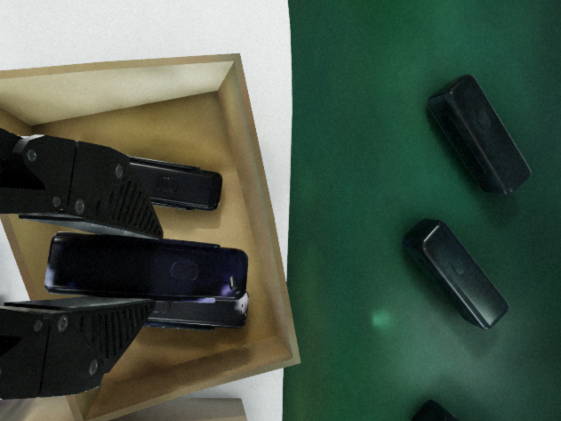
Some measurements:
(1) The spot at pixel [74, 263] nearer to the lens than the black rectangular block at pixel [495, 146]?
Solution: Yep
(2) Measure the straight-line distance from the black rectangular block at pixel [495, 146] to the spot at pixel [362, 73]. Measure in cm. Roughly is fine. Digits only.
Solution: 12
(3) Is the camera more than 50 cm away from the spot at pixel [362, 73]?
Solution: Nope
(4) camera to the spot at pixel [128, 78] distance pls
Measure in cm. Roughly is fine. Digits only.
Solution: 24
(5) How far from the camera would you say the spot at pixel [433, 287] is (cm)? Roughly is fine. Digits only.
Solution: 35
